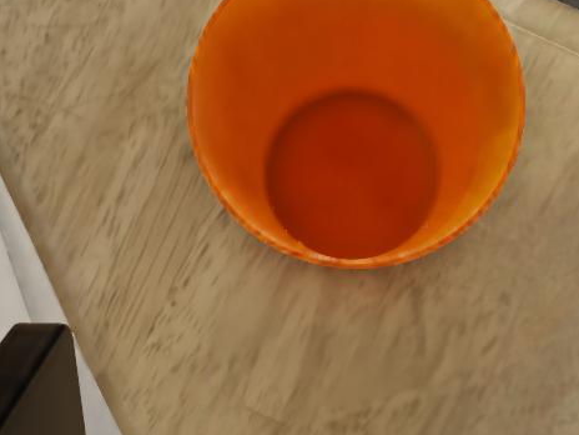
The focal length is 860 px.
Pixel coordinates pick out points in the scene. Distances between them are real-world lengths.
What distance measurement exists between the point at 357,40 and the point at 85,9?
0.099 metres

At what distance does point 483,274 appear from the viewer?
0.273 meters

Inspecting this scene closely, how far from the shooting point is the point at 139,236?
0.924 ft

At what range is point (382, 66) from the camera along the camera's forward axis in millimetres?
260

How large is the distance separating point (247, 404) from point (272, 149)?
8.2 cm

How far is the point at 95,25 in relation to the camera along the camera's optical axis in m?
0.293

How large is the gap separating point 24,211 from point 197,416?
8.7 cm

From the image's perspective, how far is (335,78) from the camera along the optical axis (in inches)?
10.62

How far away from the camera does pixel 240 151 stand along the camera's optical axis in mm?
245

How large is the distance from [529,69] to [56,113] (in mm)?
155

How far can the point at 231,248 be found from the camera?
0.279 meters

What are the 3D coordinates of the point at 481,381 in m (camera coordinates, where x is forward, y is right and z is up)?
(0.268, 0.061, -0.052)

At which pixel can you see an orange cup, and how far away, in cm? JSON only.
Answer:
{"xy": [305, 109], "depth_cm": 28.2}

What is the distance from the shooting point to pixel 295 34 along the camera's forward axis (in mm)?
238

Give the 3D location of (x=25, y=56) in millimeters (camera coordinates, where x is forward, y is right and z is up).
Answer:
(293, -86, 52)
